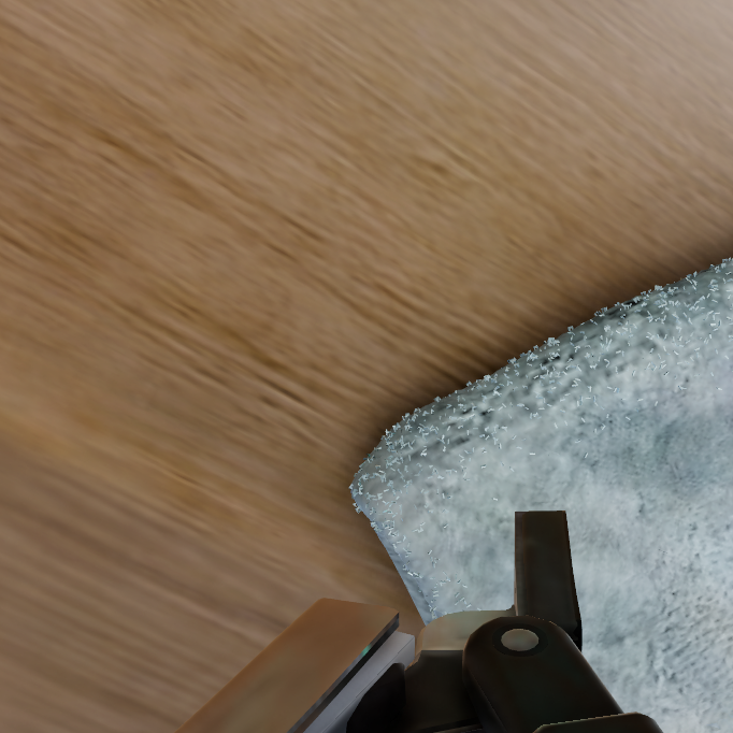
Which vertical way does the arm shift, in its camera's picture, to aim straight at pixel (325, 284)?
Up.
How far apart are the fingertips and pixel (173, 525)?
142 mm.
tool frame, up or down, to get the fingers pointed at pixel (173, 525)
Down.
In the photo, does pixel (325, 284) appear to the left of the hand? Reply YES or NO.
YES.
